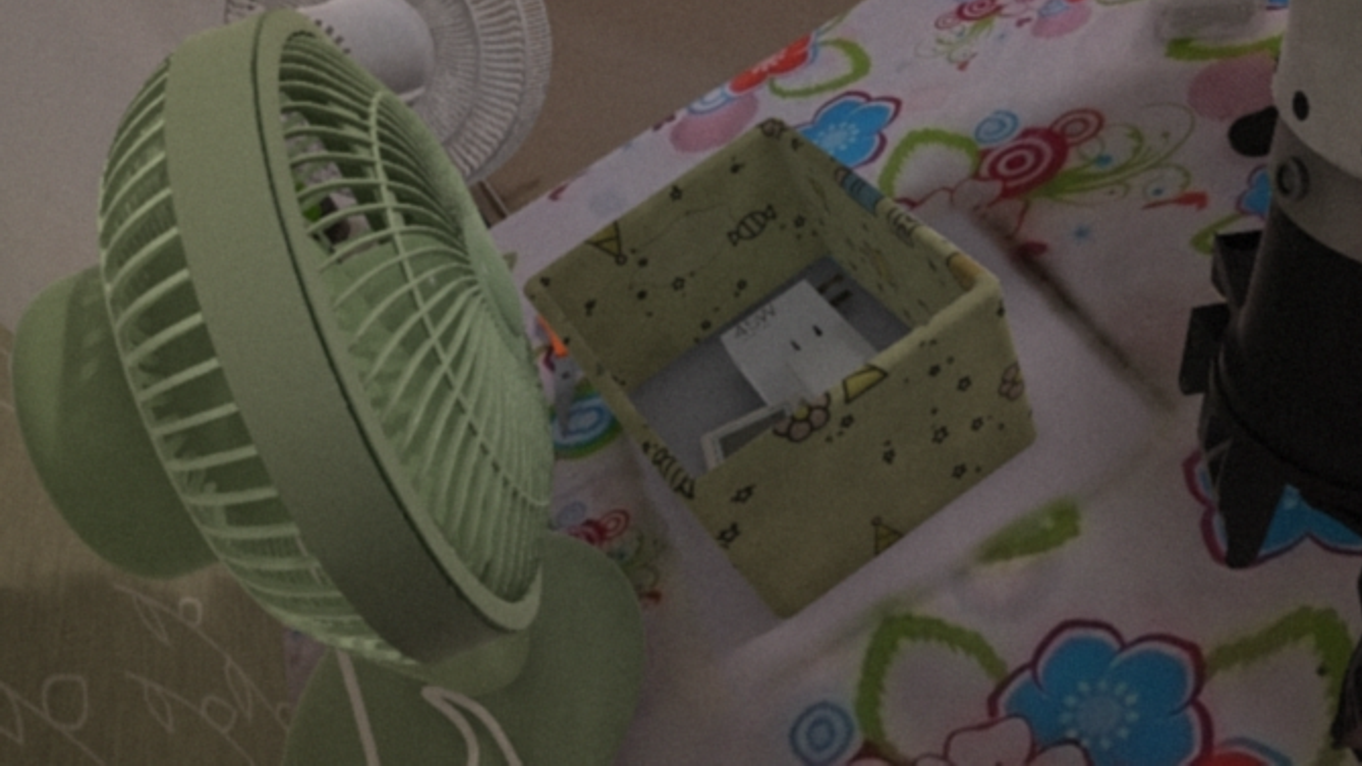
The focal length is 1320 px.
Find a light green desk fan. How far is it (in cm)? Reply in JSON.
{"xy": [373, 386], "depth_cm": 38.9}
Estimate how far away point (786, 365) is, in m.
0.632
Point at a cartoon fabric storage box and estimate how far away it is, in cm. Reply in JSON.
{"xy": [823, 461], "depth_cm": 54.2}
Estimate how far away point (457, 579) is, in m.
0.381
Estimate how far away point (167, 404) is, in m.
0.399
